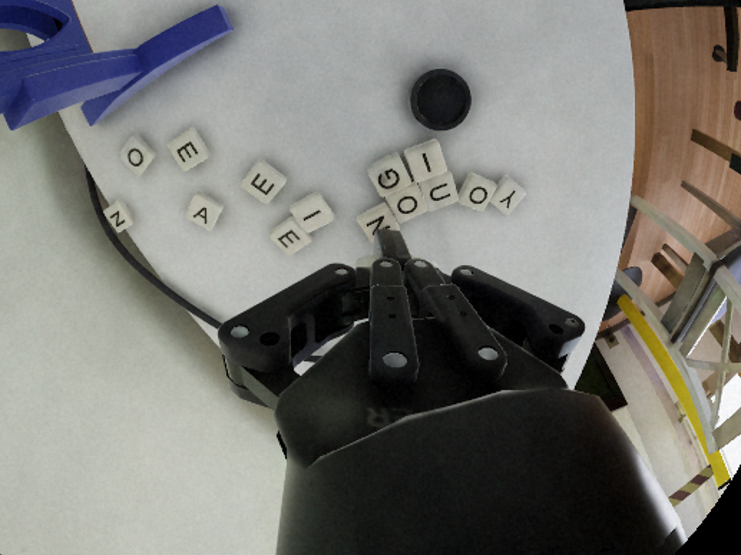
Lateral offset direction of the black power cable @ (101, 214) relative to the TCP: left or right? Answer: Left
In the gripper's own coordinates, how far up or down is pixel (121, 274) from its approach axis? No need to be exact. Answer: 5 cm down
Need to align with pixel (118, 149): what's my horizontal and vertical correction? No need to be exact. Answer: 16 cm to the left, 6 cm up
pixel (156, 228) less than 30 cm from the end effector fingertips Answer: Yes
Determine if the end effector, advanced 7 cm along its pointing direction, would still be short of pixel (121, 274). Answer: No
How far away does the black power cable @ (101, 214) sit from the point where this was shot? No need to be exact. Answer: ~18 cm
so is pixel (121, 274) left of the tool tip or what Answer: Yes
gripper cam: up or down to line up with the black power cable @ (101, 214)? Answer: Up
